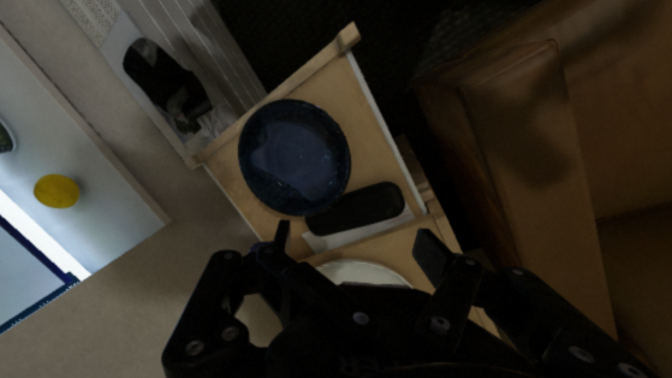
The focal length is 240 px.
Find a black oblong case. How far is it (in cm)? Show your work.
Location: (373, 202)
Edge pixels: (305, 223), (402, 195)
Size in the image = sqrt((402 - 305)**2 + (223 - 195)**2) = 101 px
Physical size ~ 17.9 cm
Distance from the camera = focal length * physical size / size in the image = 240 * 17.9 / 101 = 42.5 cm
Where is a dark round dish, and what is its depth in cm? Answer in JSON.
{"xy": [292, 154], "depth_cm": 42.3}
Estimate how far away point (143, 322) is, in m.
0.412
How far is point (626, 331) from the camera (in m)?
0.439
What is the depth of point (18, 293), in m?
0.568
